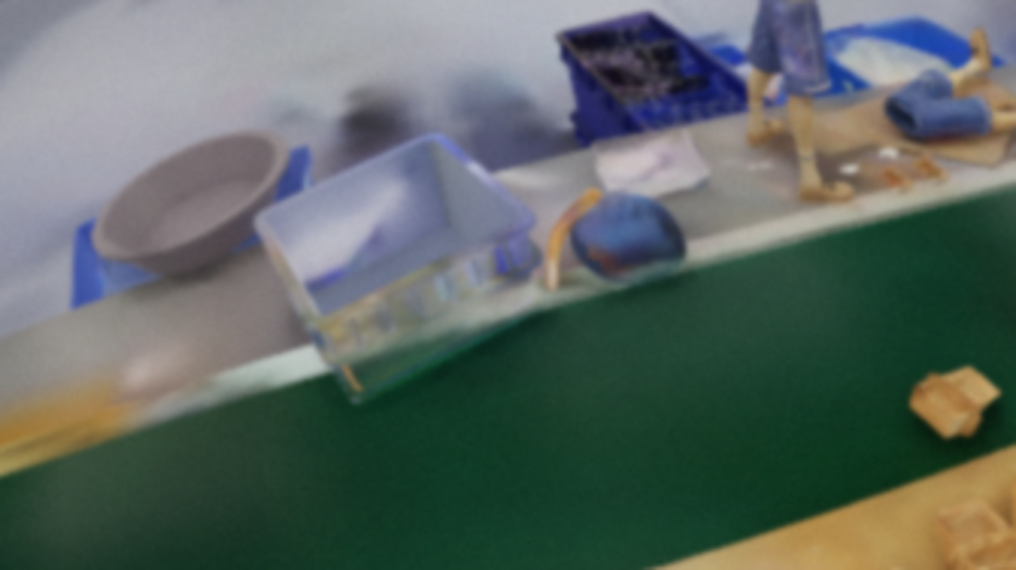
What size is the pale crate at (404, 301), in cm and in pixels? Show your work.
True size ≈ 26.8 cm
Edge pixels: (297, 314), (521, 202)
Apparent size = √((521 - 297)² + (314 - 202)²) = 250 px
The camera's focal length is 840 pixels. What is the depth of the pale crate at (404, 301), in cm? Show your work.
Depth = focal length × true size / apparent size = 840 × 26.8 / 250 = 90.0 cm
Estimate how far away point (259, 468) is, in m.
0.86
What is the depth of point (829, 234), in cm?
103.0
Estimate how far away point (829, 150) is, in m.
1.16
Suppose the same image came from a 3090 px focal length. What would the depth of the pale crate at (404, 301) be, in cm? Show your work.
Depth = focal length × true size / apparent size = 3090 × 26.8 / 250 = 331.2 cm
